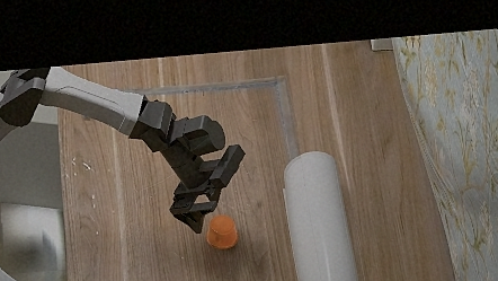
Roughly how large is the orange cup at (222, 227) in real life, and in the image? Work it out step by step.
Actual size ~ 6.4 cm
Opposite edges: (222, 215), (222, 249)
Size in pixels = 249 - 215 = 34 px
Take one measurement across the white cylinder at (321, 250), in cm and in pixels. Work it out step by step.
Actual size ~ 11.2 cm
Opposite edges: (293, 256), (351, 245)
Size in pixels = sqrt((351 - 293)**2 + (256 - 245)**2) = 59 px
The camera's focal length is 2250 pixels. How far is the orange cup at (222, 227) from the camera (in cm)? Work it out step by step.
Depth = focal length * actual size / size in pixels = 2250 * 6.4 / 34 = 423.5 cm
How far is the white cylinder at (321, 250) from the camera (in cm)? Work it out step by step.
Depth = focal length * actual size / size in pixels = 2250 * 11.2 / 59 = 427.1 cm
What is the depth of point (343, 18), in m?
2.502
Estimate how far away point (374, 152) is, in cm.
447.8
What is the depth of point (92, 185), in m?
4.455
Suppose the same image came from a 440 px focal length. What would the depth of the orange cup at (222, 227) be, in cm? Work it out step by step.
Depth = focal length * actual size / size in pixels = 440 * 6.4 / 34 = 82.8 cm
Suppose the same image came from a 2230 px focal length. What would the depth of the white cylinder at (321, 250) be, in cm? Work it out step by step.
Depth = focal length * actual size / size in pixels = 2230 * 11.2 / 59 = 423.3 cm
